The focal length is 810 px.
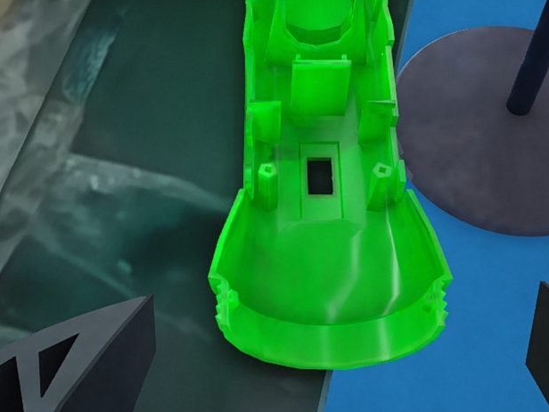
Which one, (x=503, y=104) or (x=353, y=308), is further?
(x=503, y=104)

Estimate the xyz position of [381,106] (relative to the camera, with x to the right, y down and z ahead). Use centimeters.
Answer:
(2.7, -2.5, 20.8)

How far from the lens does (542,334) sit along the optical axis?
12.6 centimetres

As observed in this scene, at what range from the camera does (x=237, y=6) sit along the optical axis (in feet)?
0.85

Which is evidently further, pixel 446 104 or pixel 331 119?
pixel 446 104

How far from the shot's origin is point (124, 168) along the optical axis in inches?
8.90

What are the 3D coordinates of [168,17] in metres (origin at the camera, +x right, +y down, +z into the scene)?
(-0.033, -0.059, 0.254)

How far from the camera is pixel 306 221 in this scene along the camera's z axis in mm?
205

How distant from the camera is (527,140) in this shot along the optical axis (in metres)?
1.07

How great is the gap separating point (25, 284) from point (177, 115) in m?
0.07

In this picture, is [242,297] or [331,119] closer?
[242,297]

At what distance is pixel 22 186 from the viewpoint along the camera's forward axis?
0.22 meters

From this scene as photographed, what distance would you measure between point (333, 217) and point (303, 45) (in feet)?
0.18

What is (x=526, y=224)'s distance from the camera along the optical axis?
1.03 meters

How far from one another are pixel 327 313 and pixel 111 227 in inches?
2.46

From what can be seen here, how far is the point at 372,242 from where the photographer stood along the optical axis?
8.04 inches

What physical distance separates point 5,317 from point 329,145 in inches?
3.76
